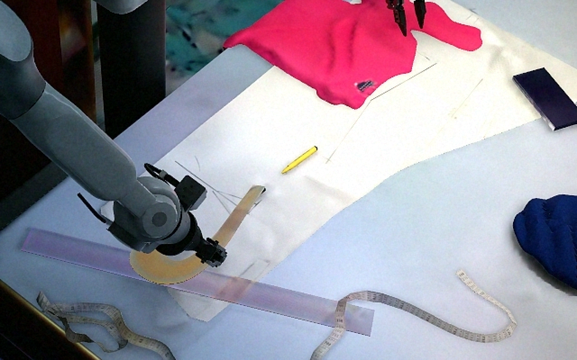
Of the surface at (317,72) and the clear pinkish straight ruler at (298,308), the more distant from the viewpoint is the surface at (317,72).
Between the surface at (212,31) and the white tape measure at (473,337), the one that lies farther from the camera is the surface at (212,31).
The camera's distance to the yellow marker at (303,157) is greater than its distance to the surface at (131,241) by 1.5 feet.
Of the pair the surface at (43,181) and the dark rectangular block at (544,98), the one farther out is the surface at (43,181).
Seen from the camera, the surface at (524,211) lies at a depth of 5.9 feet.
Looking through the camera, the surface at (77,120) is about 4.1 feet away.
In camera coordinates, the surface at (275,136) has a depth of 6.2 feet.
